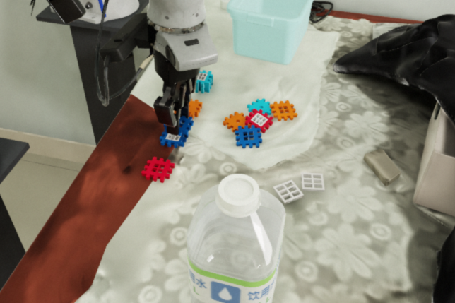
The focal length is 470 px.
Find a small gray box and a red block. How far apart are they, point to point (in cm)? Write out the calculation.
Small gray box: at (381, 169), depth: about 79.6 cm
Red block: at (164, 171), depth: about 79.3 cm
Difference across the image: about 37.0 cm
Depth difference = 79.6 - 79.3 = 0.3 cm
Straight-line distance = sqrt(difference across the image^2 + depth difference^2) = sqrt(37.0^2 + 0.3^2) = 37.0 cm
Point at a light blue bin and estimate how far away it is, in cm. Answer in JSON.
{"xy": [275, 11], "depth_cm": 120.0}
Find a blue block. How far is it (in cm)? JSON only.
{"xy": [253, 143], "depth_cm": 85.1}
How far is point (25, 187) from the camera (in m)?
1.832
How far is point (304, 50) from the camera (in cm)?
111.1
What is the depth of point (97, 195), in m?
0.757
